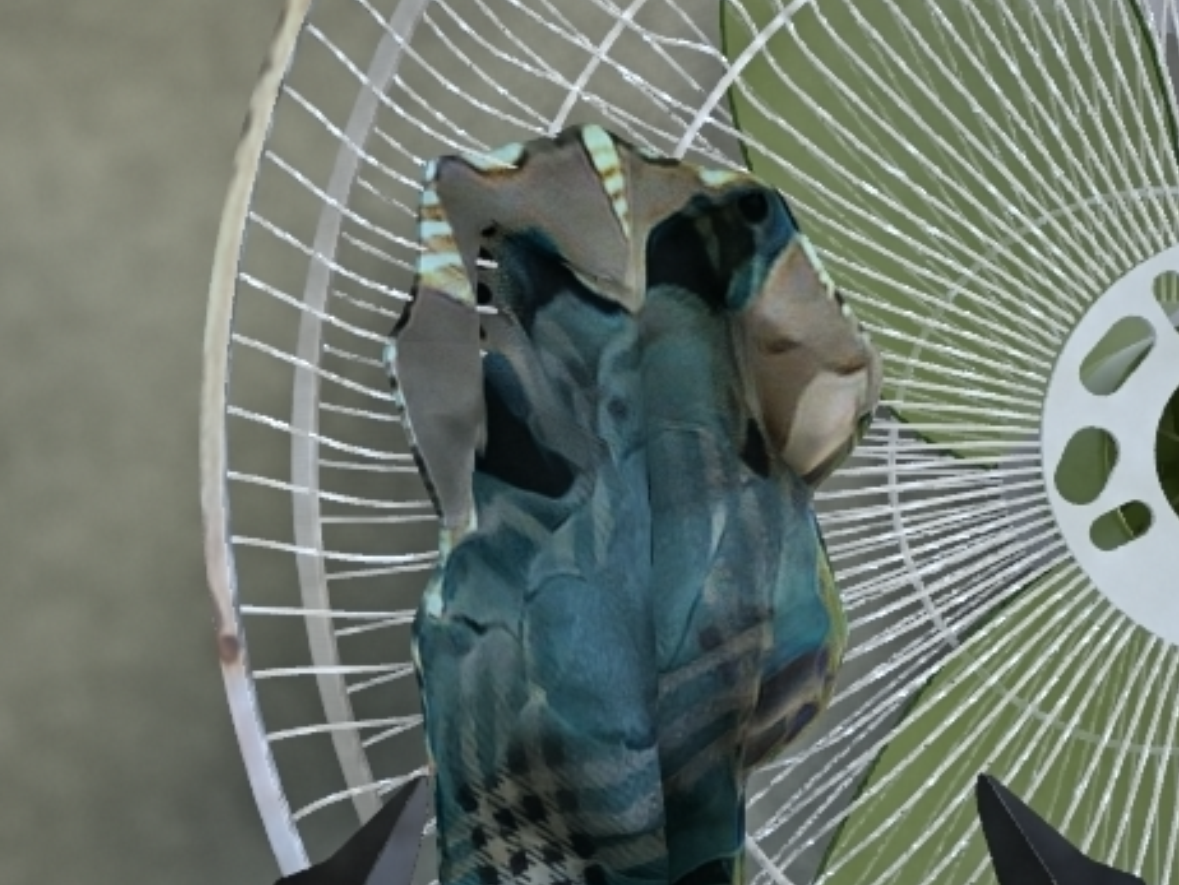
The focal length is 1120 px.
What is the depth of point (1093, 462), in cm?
25.5
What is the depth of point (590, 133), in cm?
24.9
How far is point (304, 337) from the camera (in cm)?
23.9
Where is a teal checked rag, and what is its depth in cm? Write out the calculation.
Position in the image: (565, 659)
Edge pixels: (434, 506), (829, 559)
Size in pixels = √((829 − 434)² + (559 − 506)²) = 399 px
True size ≈ 8.3 cm
Distance = focal length × true size / size in pixels = 1120 × 8.3 / 399 = 23.3 cm
